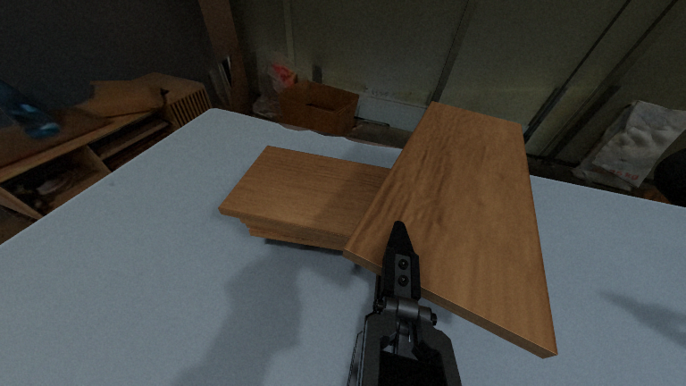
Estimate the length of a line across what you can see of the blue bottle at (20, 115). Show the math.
True span ≈ 12.2 cm
Edge pixels: (14, 123), (33, 102)
Span in pixels = √((33 − 14)² + (123 − 102)²) = 28 px
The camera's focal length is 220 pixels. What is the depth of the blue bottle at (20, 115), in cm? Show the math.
Depth = focal length × true span ÷ span in pixels = 220 × 12.2 ÷ 28 = 95.9 cm
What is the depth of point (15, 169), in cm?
94.9
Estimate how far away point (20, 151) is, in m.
1.009
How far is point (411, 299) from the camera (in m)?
0.109
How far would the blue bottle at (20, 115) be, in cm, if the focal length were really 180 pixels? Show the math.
Depth = focal length × true span ÷ span in pixels = 180 × 12.2 ÷ 28 = 78.4 cm
